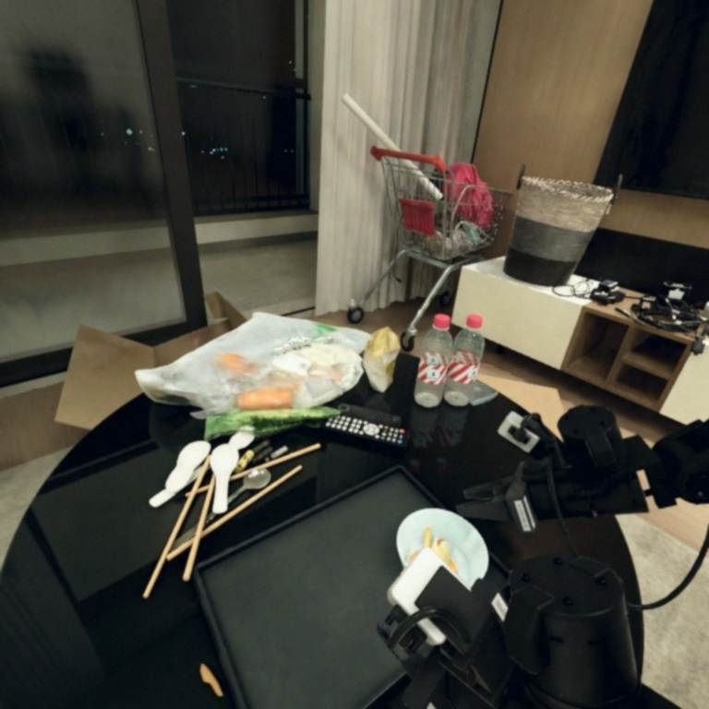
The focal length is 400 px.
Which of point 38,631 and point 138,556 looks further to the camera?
point 138,556

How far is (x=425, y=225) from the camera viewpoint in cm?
187.5

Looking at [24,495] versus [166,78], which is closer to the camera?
[24,495]

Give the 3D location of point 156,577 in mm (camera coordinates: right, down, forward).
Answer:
(-253, 285, 507)

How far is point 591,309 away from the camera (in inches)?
60.28

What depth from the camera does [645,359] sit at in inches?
58.85

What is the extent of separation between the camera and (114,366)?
133.4 cm

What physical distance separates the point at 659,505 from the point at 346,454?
456 millimetres

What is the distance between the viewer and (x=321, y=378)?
2.545 feet

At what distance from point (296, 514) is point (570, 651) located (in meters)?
0.466

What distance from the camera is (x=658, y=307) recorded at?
4.793ft

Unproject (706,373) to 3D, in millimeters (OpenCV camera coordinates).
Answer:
(1172, 63, 1318)

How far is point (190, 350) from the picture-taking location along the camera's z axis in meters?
1.722

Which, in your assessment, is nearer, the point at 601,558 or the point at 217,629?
the point at 217,629

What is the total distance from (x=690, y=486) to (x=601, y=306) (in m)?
1.330

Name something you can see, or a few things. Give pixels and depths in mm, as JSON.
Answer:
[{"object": "wooden chopstick", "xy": [194, 546], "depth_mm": 523}, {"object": "cabinet", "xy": [525, 333], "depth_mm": 1763}, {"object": "water bottle", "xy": [433, 381], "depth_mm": 826}, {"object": "woven basket", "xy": [559, 230], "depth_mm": 1584}, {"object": "white plastic bag", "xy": [232, 363], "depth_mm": 799}]

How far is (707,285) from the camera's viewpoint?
1.569 metres

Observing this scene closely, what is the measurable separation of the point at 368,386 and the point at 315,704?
599mm
